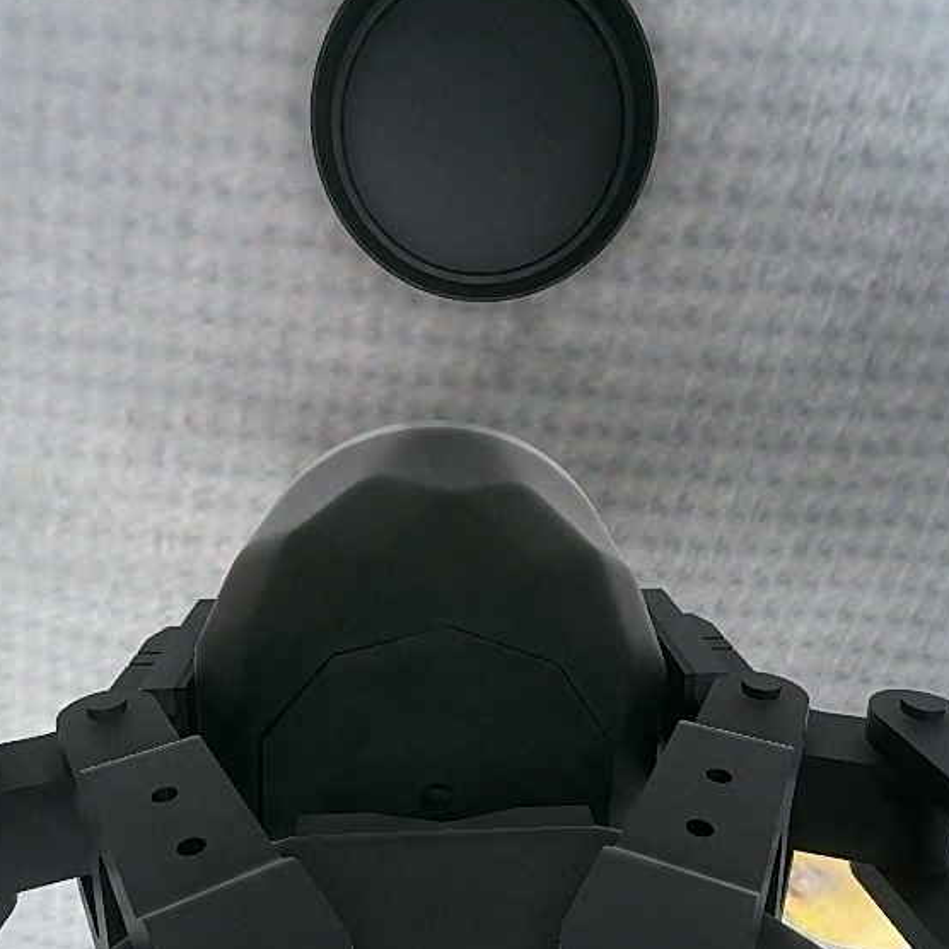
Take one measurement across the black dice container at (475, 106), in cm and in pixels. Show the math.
True span ≈ 8.3 cm
Opposite edges: (312, 145), (655, 145)
Apparent span = 655 − 312 = 343 px
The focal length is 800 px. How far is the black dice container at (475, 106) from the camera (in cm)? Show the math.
Depth = focal length × true span ÷ apparent span = 800 × 8.3 ÷ 343 = 19.4 cm
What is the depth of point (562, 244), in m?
0.21
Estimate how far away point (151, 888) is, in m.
0.07
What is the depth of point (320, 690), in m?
0.10
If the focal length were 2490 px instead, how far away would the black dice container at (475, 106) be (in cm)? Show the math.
Depth = focal length × true span ÷ apparent span = 2490 × 8.3 ÷ 343 = 60.3 cm
